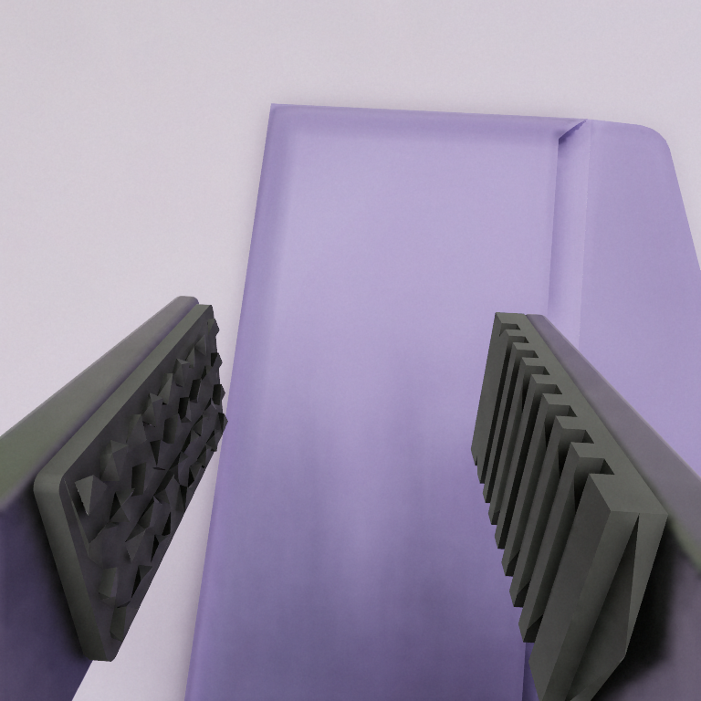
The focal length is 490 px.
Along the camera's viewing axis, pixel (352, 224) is 15.5 centimetres out.
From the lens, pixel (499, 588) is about 13.6 centimetres away.
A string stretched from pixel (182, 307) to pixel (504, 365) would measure 4.4 centimetres.
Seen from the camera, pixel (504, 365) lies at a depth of 6.3 centimetres.
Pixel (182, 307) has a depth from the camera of 6.6 centimetres.
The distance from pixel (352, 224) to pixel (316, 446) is 7.1 centimetres.
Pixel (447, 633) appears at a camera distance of 13.6 centimetres.
